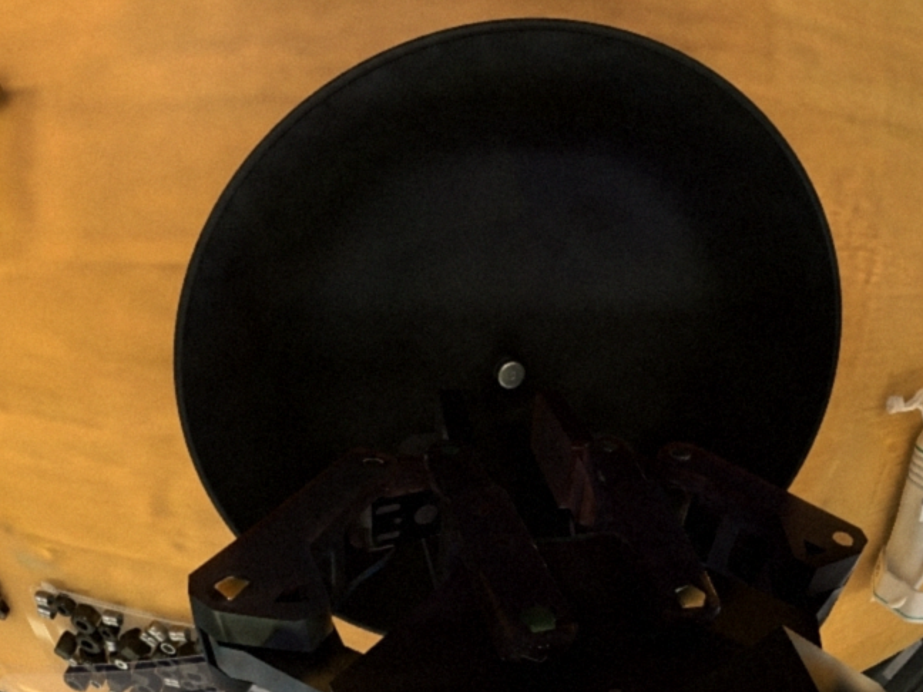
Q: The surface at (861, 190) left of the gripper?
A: Nope.
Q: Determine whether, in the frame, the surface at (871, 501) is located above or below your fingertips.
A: Below.
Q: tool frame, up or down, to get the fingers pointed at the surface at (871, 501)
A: Down.
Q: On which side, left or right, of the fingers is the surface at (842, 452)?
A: Right.
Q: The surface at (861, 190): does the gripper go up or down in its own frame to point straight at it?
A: Up.
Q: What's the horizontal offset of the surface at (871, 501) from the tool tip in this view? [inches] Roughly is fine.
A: 11in right.
